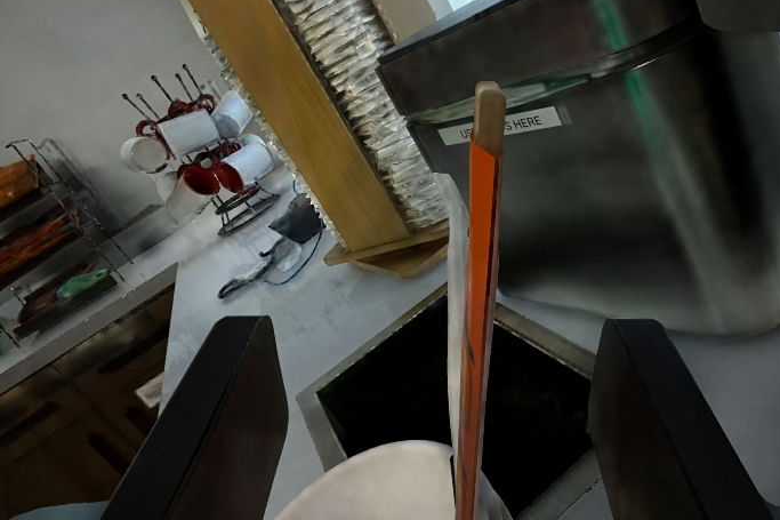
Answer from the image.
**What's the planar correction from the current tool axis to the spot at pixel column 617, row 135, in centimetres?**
Go 8.8 cm to the right and 3.3 cm down.

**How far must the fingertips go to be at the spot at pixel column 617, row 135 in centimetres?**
The gap is 22.1 cm.

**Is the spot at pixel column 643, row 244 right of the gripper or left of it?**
My answer: right.

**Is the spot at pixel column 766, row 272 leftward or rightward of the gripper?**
It's right for the spot at pixel column 766, row 272.

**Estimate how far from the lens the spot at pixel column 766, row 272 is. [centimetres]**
28.4 cm or so.

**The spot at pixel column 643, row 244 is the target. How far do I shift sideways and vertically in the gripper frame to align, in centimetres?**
Aligning the claw with the spot at pixel column 643, row 244 in the gripper frame takes 11.4 cm to the right and 9.7 cm down.

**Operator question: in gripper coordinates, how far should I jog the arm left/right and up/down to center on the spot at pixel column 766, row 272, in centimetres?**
The alignment correction needed for the spot at pixel column 766, row 272 in the tool frame is 17.1 cm to the right and 10.0 cm down.

